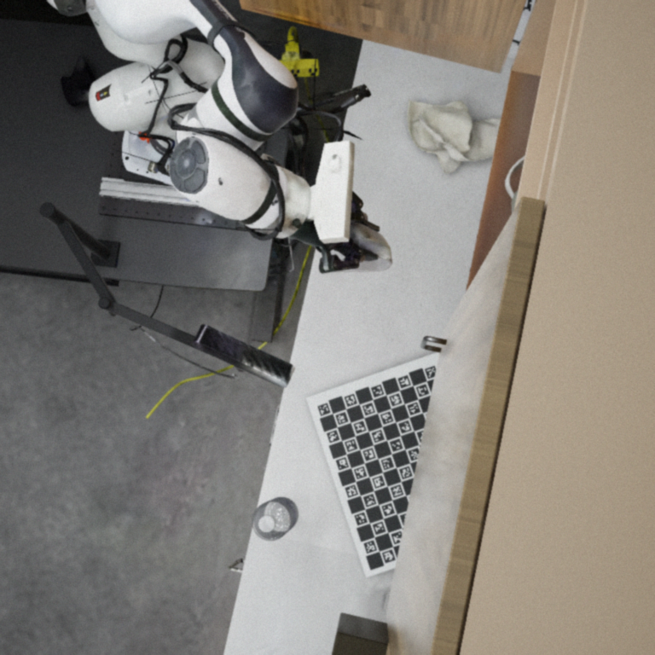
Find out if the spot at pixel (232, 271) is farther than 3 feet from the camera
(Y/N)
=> Y.
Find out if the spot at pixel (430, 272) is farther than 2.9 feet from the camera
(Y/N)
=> Y.
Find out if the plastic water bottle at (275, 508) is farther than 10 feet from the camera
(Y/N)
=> N.
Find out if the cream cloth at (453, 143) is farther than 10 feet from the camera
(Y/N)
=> N.
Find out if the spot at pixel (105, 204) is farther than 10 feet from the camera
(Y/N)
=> N.
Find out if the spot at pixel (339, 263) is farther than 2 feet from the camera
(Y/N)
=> Y.
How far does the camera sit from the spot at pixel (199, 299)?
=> The spot at pixel (199, 299) sits about 9.5 feet away.
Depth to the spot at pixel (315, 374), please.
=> Maybe 6.5 feet.
